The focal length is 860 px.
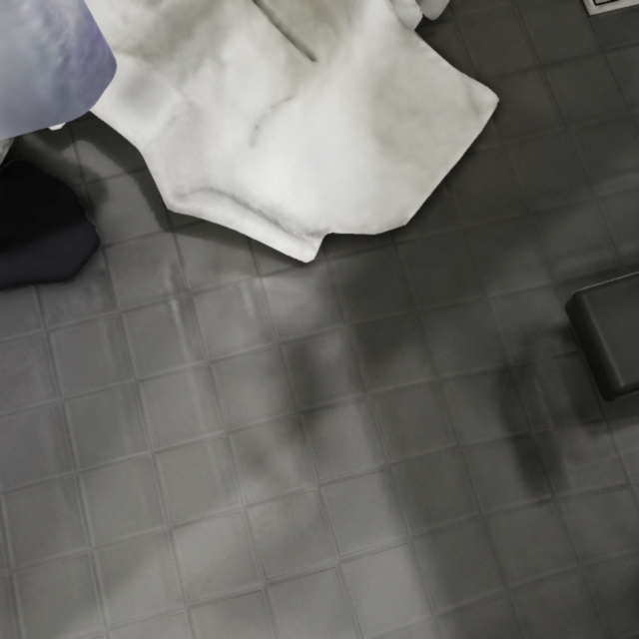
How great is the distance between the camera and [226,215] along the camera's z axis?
56.8cm

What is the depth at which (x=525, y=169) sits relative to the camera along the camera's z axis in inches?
24.85

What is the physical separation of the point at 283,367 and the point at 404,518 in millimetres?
130

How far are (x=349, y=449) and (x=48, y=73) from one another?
316 mm

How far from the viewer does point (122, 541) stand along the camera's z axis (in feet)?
1.830

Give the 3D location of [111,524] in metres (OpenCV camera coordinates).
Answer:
(-0.136, 0.134, 0.560)

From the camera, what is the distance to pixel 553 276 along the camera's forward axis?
0.610 meters

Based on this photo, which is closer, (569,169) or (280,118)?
(280,118)

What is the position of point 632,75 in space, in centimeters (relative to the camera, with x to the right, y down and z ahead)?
(24.0, -18.7, 65.5)

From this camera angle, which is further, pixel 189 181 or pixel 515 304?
pixel 515 304

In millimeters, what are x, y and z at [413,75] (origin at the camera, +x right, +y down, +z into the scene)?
(69, -178, 624)

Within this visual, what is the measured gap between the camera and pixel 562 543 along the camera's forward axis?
560 mm

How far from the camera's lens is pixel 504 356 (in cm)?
59.4

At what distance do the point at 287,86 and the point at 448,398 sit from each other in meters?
0.236

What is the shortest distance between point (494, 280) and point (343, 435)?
15.5cm

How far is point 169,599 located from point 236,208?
0.258 m

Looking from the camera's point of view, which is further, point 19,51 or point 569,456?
point 569,456

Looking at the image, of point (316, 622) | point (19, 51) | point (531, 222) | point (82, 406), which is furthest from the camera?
point (531, 222)

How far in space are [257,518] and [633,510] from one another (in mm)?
249

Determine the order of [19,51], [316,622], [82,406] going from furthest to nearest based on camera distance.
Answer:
[82,406] > [316,622] > [19,51]

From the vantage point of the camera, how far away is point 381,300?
604 mm

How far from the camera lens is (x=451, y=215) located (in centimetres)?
62.1

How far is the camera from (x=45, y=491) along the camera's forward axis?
1.856 ft
